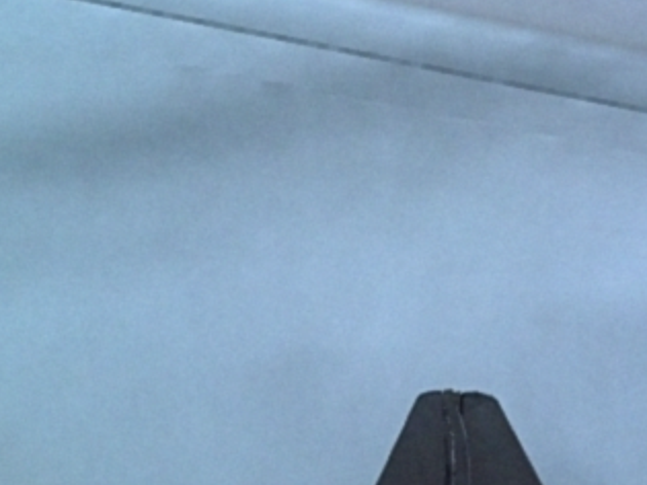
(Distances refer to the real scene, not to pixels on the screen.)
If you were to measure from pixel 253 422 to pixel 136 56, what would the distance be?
4.9 cm

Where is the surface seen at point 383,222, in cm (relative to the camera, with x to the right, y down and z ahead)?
(0.7, -0.2, 13.2)

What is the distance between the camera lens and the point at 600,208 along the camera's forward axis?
12.9 cm

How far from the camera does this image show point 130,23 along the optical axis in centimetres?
12.7

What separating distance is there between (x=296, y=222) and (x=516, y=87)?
0.032m

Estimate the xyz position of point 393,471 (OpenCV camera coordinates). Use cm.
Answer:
(0.5, 1.7, 8.0)

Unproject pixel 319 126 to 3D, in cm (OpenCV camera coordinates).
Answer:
(0.0, -1.4, 12.9)

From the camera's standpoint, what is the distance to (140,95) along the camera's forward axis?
0.130 meters

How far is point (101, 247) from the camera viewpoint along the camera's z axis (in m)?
0.136

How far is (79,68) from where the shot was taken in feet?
0.426

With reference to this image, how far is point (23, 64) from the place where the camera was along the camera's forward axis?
0.428ft

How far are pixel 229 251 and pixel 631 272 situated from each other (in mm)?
51

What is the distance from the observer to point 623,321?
13.3 cm

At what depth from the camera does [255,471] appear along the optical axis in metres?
0.144

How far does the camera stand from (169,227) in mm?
135

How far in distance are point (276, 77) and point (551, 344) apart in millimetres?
49
